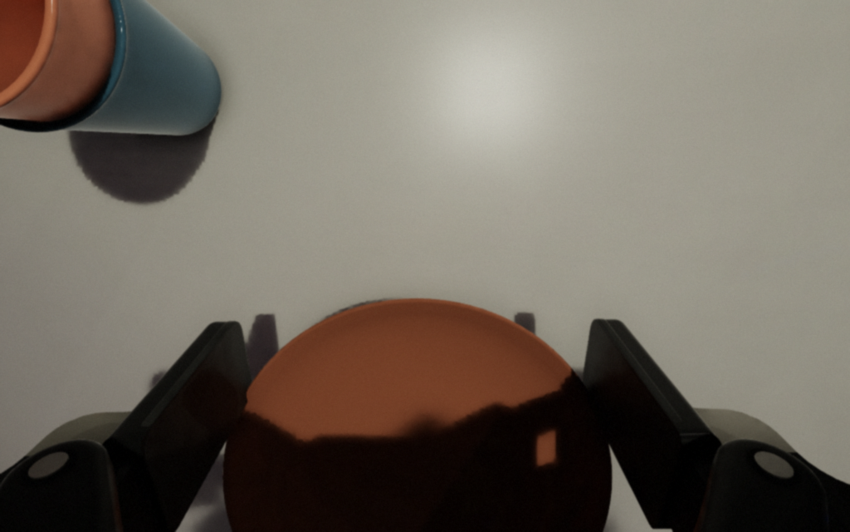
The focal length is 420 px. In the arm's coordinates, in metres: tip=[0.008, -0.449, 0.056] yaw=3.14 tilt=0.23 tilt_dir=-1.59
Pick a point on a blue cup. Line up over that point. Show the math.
Blue cup: at (180, 82)
Spot straight below the gripper: (419, 297)
Error right in the picture ≈ -0.060 m
Error up in the picture ≈ 0.064 m
Picture right, in the arm's axes = (cos(yaw), sin(yaw)) = (cos(3.14), sin(3.14)) = (-1.000, 0.002)
Picture up, in the arm's axes = (-sin(yaw), cos(yaw)) = (-0.002, -1.000)
Move = error right · picture right + error up · picture up = -0.060 · (-1.000, 0.002) + 0.064 · (-0.002, -1.000) = (0.060, -0.064) m
Goal = tip + move = (0.008, -0.449) + (0.060, -0.064) = (0.068, -0.513) m
Distance to move = √(0.060² + (-0.064)²) = 0.088 m
Lined up already (within 0.02 m)? 0.088 ≥ 0.02, so no
